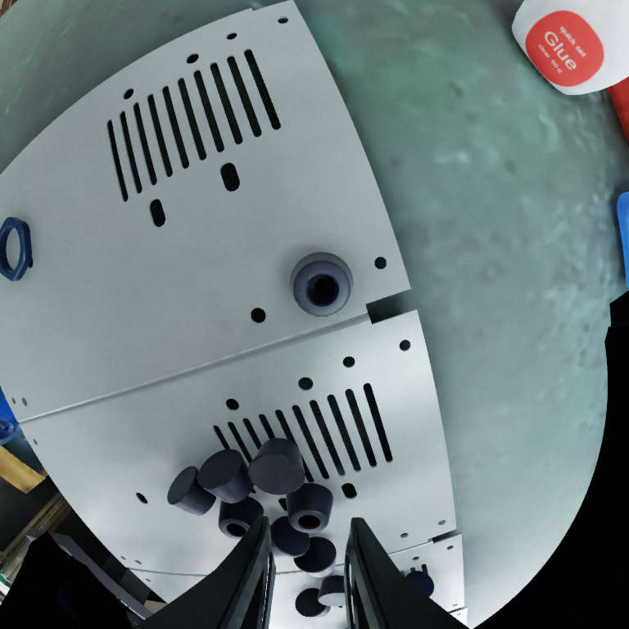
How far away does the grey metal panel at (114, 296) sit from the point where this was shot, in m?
That's 0.091 m.
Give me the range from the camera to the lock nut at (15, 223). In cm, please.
The camera is 8.0 cm from the lock nut at (15, 223).
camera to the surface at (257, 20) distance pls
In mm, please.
Roughly 70 mm.
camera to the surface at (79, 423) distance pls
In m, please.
I'd say 0.103 m.
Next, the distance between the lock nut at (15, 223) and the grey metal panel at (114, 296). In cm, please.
Straight line: 6.2 cm.
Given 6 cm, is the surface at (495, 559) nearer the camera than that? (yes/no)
No
